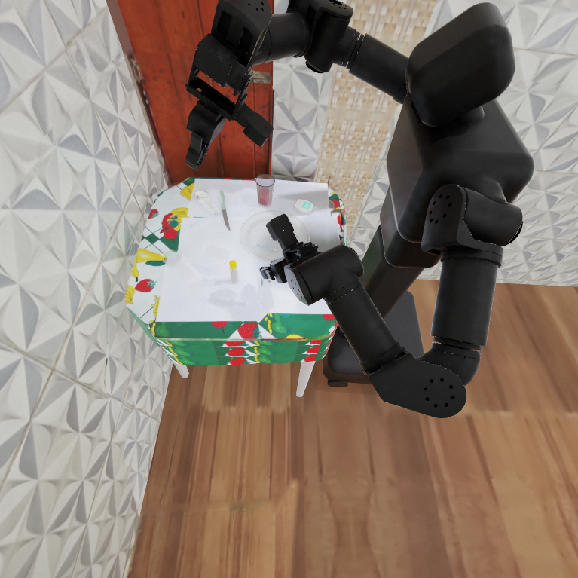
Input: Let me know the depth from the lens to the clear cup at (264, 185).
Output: About 1.064 metres from the camera.
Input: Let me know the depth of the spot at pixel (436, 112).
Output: About 0.528 metres from the camera.
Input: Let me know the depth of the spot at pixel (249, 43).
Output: About 0.515 metres from the camera.
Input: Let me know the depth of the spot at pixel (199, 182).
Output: About 1.131 metres from the camera.
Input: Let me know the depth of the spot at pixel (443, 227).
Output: About 0.489 metres from the camera.
